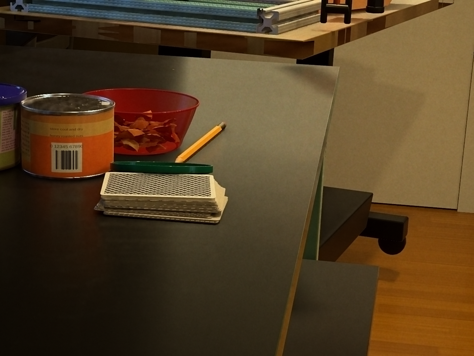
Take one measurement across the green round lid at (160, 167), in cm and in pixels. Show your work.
True size ~ 8.9 cm
Edge pixels: (110, 166), (212, 169)
Size in the image = sqrt((212 - 110)**2 + (169 - 166)**2) = 102 px
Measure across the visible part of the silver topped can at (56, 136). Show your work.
True size ~ 8.0 cm
Edge pixels: (21, 136), (113, 136)
Size in the image = 113 - 21 = 92 px
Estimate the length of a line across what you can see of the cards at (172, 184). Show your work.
True size ~ 9.0 cm
Edge pixels: (103, 183), (214, 186)
Size in the image = sqrt((214 - 103)**2 + (186 - 183)**2) = 111 px
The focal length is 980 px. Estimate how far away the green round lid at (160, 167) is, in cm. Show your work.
Distance = focal length * true size / size in the image = 980 * 8.9 / 102 = 85.5 cm
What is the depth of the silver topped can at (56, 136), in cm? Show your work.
Distance = focal length * true size / size in the image = 980 * 8.0 / 92 = 85.2 cm
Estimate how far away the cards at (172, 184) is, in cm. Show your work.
Distance = focal length * true size / size in the image = 980 * 9.0 / 111 = 79.5 cm
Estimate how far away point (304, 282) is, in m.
1.433
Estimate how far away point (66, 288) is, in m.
0.618
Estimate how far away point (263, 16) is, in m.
1.586
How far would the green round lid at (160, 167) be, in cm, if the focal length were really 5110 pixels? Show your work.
Distance = focal length * true size / size in the image = 5110 * 8.9 / 102 = 445.9 cm
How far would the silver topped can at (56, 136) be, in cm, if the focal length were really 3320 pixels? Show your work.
Distance = focal length * true size / size in the image = 3320 * 8.0 / 92 = 288.7 cm
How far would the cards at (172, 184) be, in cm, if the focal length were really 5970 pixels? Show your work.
Distance = focal length * true size / size in the image = 5970 * 9.0 / 111 = 484.1 cm
